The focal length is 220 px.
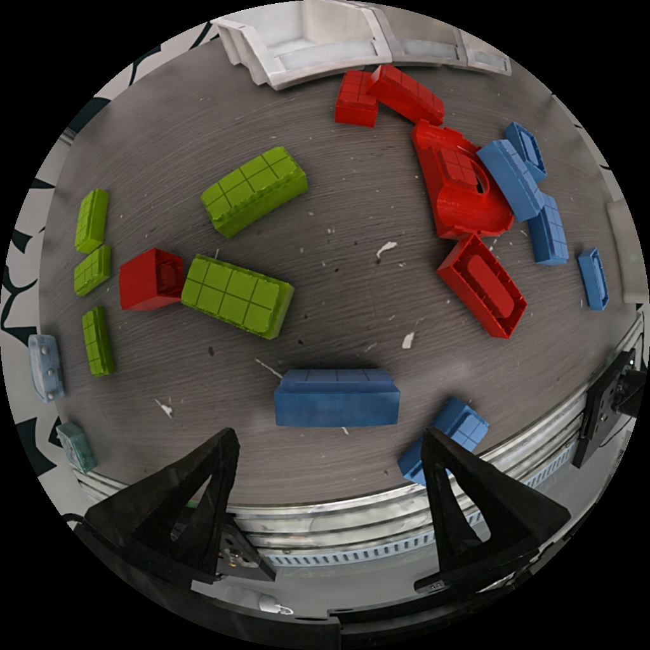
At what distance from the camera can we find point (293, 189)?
0.405 feet

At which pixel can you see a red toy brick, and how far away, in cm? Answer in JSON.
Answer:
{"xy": [141, 288], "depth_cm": 10.6}

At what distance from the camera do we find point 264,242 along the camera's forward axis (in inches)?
5.32

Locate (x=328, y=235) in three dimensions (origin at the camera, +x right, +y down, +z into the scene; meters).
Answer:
(0.002, -0.057, 0.134)

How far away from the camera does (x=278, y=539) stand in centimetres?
14.4

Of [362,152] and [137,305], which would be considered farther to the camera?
[362,152]

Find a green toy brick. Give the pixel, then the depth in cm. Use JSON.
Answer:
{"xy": [263, 298], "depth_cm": 11.2}

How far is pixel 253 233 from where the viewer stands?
0.14 m

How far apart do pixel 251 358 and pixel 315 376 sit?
47 mm

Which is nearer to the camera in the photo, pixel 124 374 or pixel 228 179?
pixel 228 179

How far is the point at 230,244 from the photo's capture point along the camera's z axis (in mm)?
136

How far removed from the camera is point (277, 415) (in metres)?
0.11

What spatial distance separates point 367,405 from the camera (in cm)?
10.6

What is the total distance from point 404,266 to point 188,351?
159 mm

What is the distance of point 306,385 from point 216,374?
0.07m

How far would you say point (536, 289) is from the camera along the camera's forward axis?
0.430ft

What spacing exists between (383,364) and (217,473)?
0.11 metres

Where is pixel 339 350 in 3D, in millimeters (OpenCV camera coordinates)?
(9, 16, 137)
